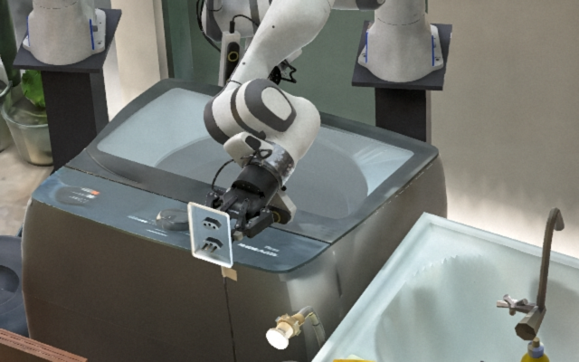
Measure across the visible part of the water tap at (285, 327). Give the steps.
Real size ≈ 8.1 cm
Edge pixels: (270, 343), (300, 313)
Apparent size = sqrt((300 - 270)^2 + (343 - 313)^2) = 42 px
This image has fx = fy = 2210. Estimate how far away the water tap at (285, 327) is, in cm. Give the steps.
Depth = focal length * real size / apparent size = 2210 * 8.1 / 42 = 426.2 cm
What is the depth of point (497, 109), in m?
5.58
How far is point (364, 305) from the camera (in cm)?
424.7
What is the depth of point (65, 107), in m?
5.06
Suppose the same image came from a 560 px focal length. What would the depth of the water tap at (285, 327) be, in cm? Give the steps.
Depth = focal length * real size / apparent size = 560 * 8.1 / 42 = 108.0 cm
